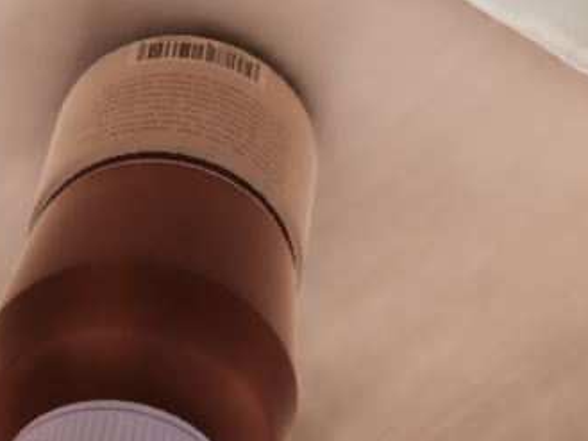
In this picture, how far from the camera is the spot at 124,116?
The depth is 294 millimeters.
The spot at 547,270 — depth?
Looks like 363 millimeters.
what depth is the spot at 429,324 at
Its depth is about 374 millimeters.
Please determine how far apart the spot at 388,154 and the spot at 429,324 are.
56 millimeters
Range to the spot at 388,154?
That's 346 millimeters.
